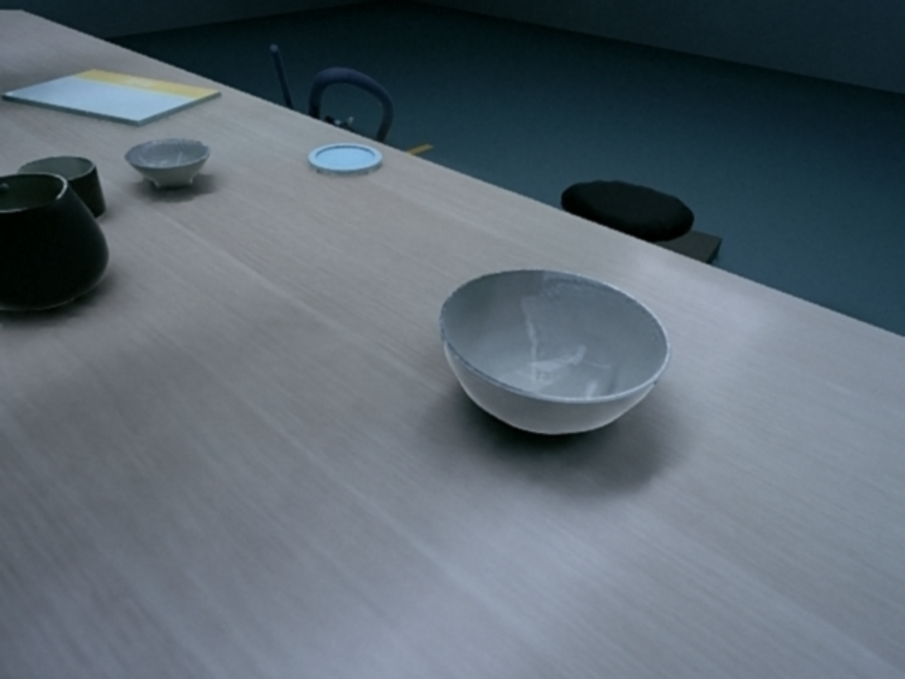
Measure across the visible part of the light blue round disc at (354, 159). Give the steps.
True size: about 7.7 cm
Edges: (308, 159), (383, 159)
Size in pixels = 383 - 308 = 75 px
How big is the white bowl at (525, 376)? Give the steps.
True size: about 12.2 cm
Edges: (445, 351), (671, 351)
Size in pixels = 671 - 445 = 226 px
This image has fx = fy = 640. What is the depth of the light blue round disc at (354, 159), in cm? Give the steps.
Depth = focal length * true size / size in pixels = 640 * 7.7 / 75 = 65.7 cm
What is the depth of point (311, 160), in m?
0.658
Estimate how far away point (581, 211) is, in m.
1.416
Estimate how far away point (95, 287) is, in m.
0.461
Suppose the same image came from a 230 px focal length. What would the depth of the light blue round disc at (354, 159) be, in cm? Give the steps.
Depth = focal length * true size / size in pixels = 230 * 7.7 / 75 = 23.6 cm
